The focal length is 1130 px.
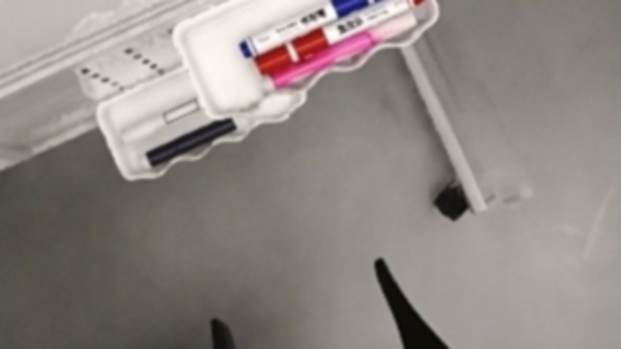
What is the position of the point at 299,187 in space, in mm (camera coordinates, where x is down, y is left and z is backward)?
(17, 16, -1550)

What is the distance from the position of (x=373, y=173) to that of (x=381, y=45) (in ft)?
2.23

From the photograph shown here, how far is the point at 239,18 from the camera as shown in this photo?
35.47 inches

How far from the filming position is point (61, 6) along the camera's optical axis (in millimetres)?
643

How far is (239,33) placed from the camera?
902 millimetres

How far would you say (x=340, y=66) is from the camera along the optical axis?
35.43 inches

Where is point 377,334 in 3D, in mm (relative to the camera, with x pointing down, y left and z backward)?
(213, -87, -1547)

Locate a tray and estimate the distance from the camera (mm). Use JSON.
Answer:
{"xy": [134, 101], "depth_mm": 1116}

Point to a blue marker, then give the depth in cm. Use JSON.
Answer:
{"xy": [303, 20], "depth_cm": 88.5}

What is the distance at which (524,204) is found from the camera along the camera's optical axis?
154.5 cm

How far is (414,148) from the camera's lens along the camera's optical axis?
154.8cm

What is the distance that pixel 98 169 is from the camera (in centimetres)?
155.4

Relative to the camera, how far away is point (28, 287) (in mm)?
1555
